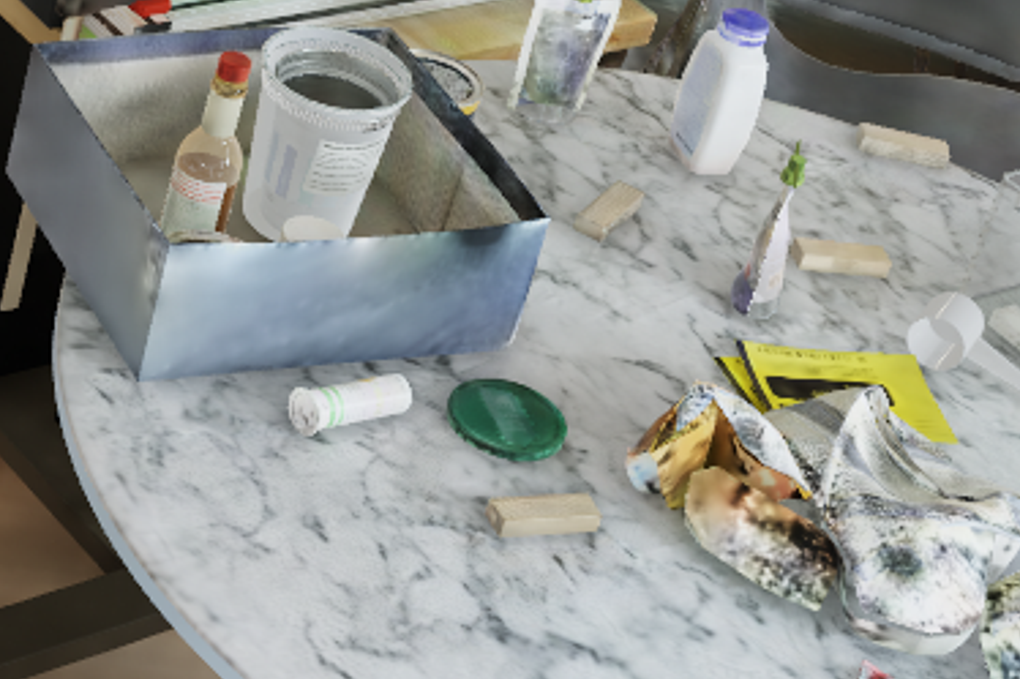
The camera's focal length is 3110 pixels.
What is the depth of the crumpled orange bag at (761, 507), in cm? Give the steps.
Physical span ≈ 15.9 cm
Edge pixels: (660, 415), (835, 575)
Span in pixels = sqrt((835 - 660)^2 + (575 - 415)^2) = 237 px
Depth = focal length * physical span / span in pixels = 3110 * 15.9 / 237 = 208.6 cm
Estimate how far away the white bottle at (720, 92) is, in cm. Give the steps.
Physical span ≈ 11.4 cm
Edge pixels: (694, 171), (736, 46)
Span in pixels = sqrt((736 - 694)^2 + (171 - 46)^2) = 132 px
Depth = focal length * physical span / span in pixels = 3110 * 11.4 / 132 = 268.6 cm
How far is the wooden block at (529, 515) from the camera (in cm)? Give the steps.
Physical span ≈ 8.0 cm
Edge pixels: (488, 518), (599, 511)
Span in pixels = sqrt((599 - 488)^2 + (518 - 511)^2) = 111 px
Depth = focal length * physical span / span in pixels = 3110 * 8.0 / 111 = 224.1 cm
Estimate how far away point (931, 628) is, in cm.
206.3
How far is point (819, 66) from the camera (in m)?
3.461
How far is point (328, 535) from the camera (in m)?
2.076
